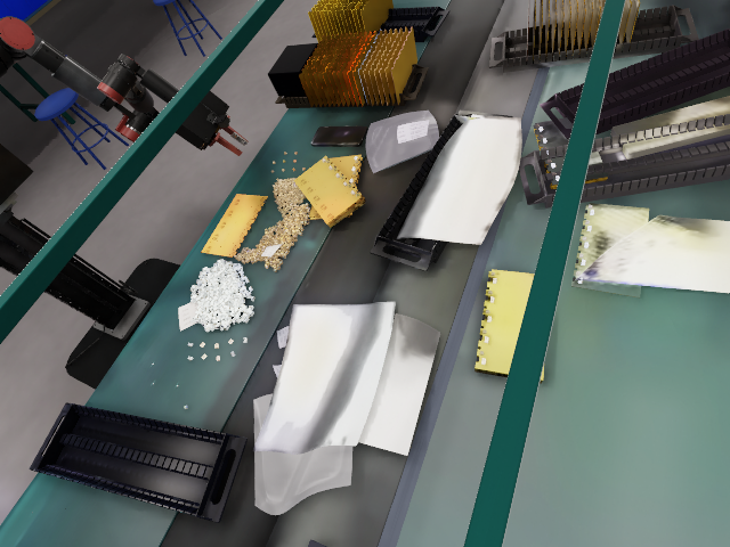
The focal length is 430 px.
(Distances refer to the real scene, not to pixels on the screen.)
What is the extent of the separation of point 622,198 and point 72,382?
7.642 ft

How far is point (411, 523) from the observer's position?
0.662 meters

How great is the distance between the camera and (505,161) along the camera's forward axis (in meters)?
0.963

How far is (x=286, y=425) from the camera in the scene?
2.600ft

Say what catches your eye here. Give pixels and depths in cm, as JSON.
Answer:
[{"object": "translucent plastic bag", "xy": [307, 478], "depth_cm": 73.0}, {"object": "large white bag", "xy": [327, 396], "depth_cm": 80.2}, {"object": "long black slotted rack", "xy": [144, 456], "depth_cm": 83.0}, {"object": "black box", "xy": [283, 73], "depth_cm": 129.4}]

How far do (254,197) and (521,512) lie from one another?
0.951m

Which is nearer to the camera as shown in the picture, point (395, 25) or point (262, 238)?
point (262, 238)

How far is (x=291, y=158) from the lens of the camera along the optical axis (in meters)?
1.240

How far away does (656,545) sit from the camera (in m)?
0.569

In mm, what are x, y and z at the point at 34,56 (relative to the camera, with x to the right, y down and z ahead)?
(-800, -527, 1039)

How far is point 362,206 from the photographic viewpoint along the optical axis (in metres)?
1.065

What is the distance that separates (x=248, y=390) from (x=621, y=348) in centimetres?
69.4

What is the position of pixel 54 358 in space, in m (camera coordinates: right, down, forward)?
(-1.558, 0.426, 2.150)

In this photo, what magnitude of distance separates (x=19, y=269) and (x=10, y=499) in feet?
3.680

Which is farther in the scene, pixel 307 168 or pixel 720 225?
pixel 307 168

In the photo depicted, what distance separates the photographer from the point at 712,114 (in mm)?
891

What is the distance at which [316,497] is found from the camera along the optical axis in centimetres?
71.9

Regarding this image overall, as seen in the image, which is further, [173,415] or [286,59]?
[286,59]
